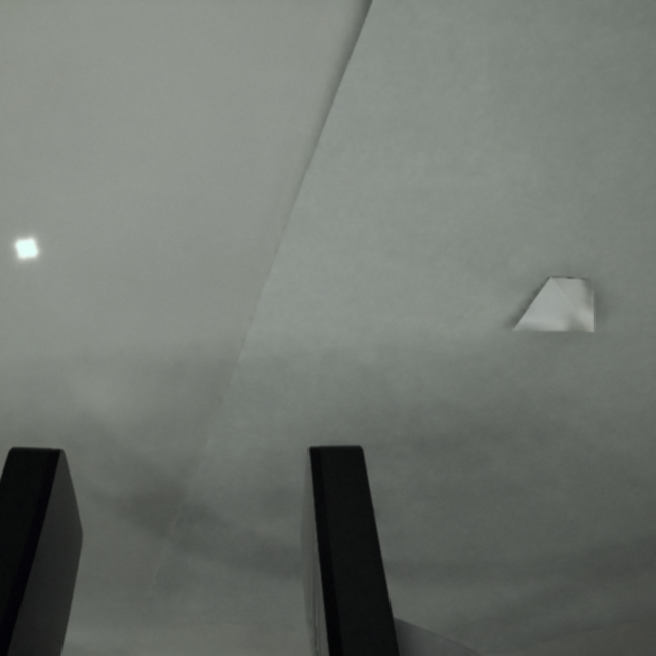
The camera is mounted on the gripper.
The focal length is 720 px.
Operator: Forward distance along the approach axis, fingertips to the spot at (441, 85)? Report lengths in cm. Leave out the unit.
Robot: 5.2
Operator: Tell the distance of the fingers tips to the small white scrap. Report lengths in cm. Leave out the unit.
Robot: 8.7
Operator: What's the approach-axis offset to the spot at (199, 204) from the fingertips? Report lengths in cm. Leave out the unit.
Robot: 5.5
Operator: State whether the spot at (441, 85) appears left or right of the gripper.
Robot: right
